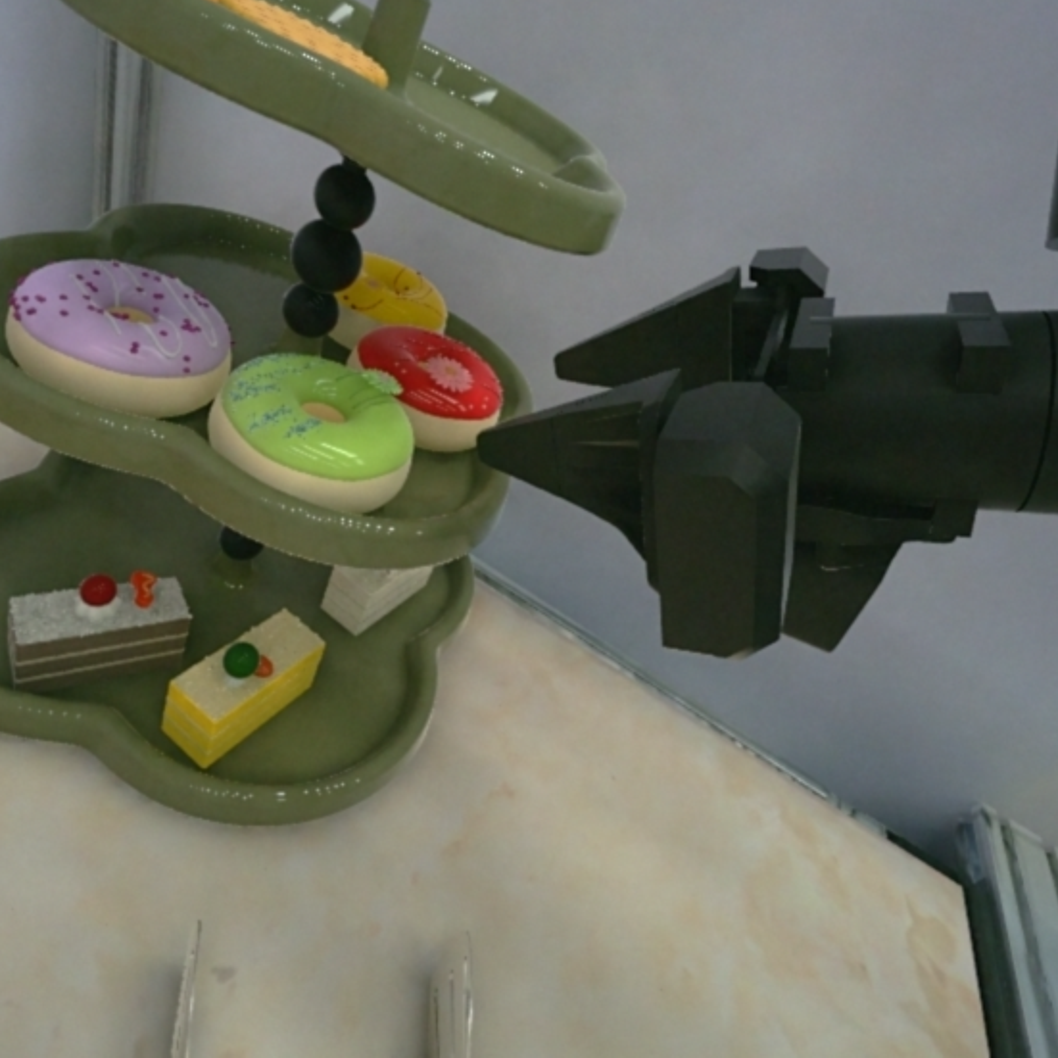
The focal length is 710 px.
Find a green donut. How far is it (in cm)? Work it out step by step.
Pixel: (354, 444)
Edge pixels: (213, 403), (410, 453)
Apparent span = √((410 - 213)² + (453 - 403)²) = 203 px
Actual span ≈ 6.6 cm
Depth = focal length × actual span / apparent span = 710 × 6.6 / 203 = 23.1 cm
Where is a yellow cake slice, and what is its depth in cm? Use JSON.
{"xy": [212, 722], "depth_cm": 27.9}
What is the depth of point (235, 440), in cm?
22.4
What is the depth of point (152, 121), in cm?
50.2
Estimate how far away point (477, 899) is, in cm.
29.9
